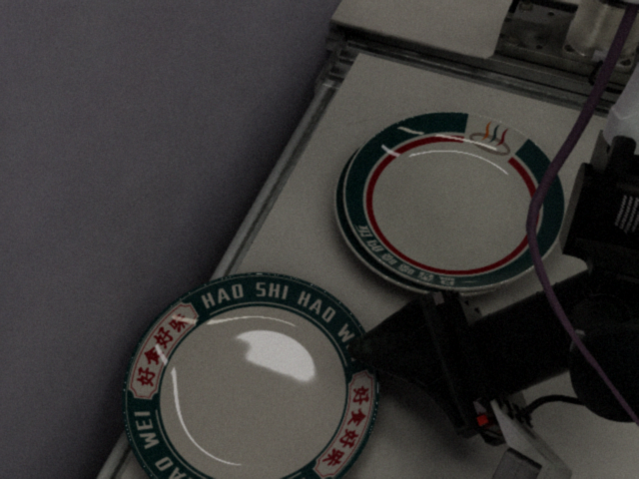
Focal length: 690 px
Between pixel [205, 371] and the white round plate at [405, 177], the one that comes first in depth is pixel [205, 371].
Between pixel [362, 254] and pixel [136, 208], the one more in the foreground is pixel [136, 208].
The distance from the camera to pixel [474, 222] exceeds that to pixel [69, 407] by 0.118m.
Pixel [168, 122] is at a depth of 0.520m.
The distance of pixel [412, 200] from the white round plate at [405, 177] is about 0.028m.
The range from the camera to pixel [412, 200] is 0.651m.
